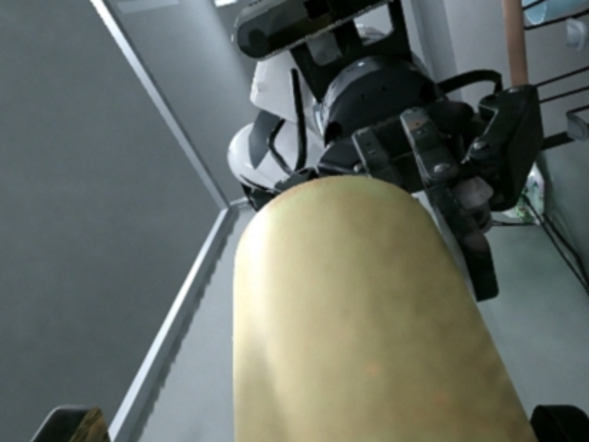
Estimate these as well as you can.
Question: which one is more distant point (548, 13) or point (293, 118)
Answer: The more distant is point (548, 13).

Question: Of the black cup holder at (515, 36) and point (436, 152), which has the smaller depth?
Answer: point (436, 152)

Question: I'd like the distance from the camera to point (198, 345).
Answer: The depth is 46.1 in.

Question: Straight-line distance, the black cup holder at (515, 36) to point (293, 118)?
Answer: That's roughly 7.9 in.

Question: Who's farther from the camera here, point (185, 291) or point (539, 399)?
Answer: Probably point (185, 291).

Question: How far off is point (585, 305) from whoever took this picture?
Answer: It's about 29.5 in away.

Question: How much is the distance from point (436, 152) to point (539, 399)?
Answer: Just about 28.4 in.

